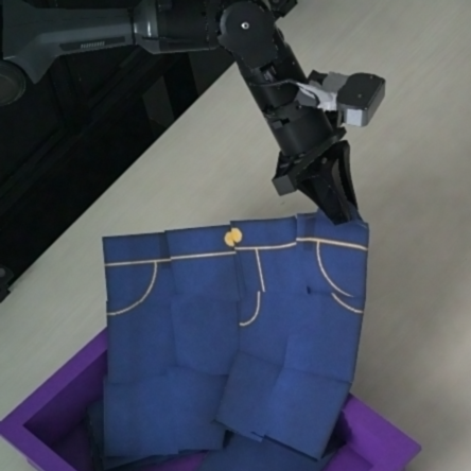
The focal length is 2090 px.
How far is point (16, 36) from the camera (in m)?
2.042
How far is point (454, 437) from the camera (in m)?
2.253
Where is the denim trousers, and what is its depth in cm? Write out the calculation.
Pixel: (292, 295)
Edge pixels: (107, 356), (353, 381)
Size in pixels = √((353 − 107)² + (381 − 356)²) = 247 px
Actual size ≈ 27.4 cm
Distance = focal length × actual size ÷ size in pixels = 2090 × 27.4 ÷ 247 = 231.8 cm
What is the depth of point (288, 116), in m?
2.091
